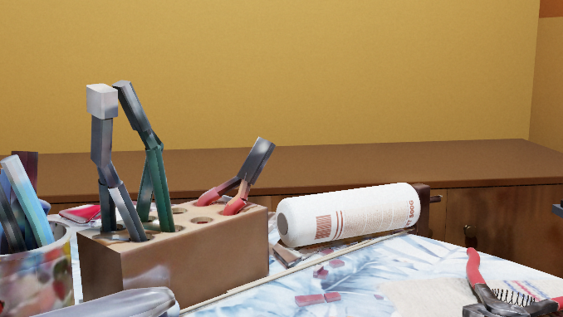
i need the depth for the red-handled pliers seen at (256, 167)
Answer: Close to 60.3 centimetres.
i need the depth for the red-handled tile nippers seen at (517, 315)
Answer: Close to 49.3 centimetres.
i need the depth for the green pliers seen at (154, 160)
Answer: Close to 51.1 centimetres.
